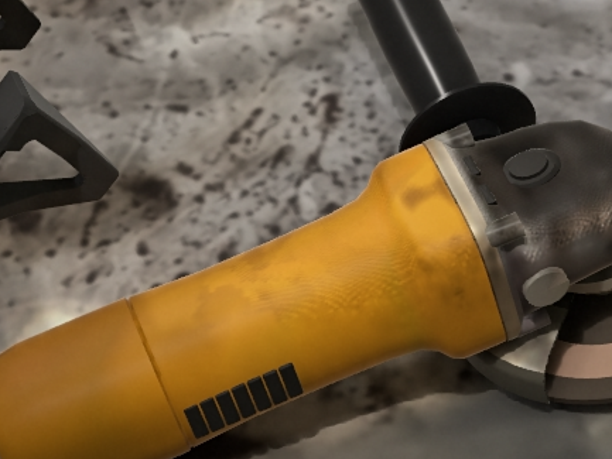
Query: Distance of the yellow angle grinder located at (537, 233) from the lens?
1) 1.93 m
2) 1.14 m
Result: 2
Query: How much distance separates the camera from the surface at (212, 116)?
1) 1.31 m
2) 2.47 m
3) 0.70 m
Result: 1
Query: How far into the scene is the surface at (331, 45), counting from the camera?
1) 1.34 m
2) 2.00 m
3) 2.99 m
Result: 1
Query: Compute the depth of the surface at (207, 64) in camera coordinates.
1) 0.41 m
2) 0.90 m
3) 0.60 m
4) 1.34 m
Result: 4
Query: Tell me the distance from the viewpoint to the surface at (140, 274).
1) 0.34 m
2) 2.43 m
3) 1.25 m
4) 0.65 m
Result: 3
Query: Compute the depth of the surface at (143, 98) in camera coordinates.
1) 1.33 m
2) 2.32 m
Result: 1
